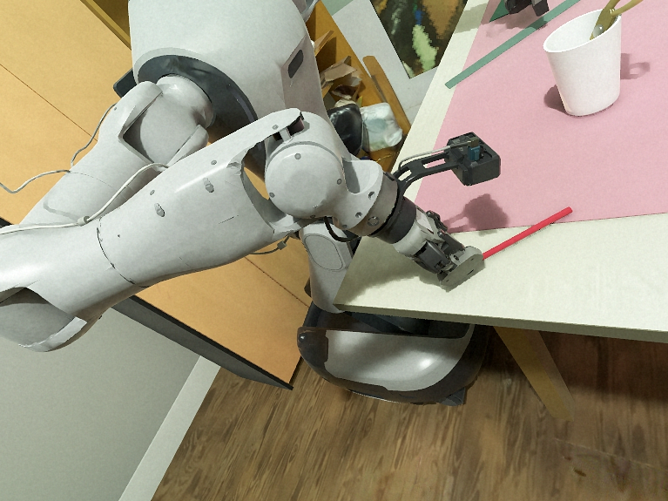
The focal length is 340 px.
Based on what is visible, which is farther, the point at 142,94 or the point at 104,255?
the point at 142,94

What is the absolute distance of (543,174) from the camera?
18.81 inches

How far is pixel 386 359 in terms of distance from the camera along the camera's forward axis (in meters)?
1.102

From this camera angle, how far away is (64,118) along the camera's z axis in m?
1.150

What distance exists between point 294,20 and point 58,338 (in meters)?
0.599

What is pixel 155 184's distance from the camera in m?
0.307

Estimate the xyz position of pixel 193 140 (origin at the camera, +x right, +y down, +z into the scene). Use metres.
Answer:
(-0.212, -0.166, 0.517)

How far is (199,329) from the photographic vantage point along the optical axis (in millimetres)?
1406

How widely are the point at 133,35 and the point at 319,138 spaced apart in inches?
18.18

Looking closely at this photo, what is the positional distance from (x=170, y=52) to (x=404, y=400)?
1.140 m

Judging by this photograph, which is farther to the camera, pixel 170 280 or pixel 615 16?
pixel 170 280

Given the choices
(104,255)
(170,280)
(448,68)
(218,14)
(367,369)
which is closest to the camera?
(104,255)

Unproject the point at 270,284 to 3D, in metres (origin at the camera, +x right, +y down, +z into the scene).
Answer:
(-0.311, 0.168, 1.669)

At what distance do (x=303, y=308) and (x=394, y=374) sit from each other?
813 mm

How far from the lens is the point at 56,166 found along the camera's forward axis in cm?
112.3

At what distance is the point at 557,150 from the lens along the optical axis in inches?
19.25

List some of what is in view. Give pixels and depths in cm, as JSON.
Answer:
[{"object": "red pencil", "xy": [508, 244], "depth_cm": 43.6}, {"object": "white cup", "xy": [595, 87], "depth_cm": 46.0}, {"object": "long green ruler", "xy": [547, 16], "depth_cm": 72.8}]

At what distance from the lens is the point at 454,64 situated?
2.840ft
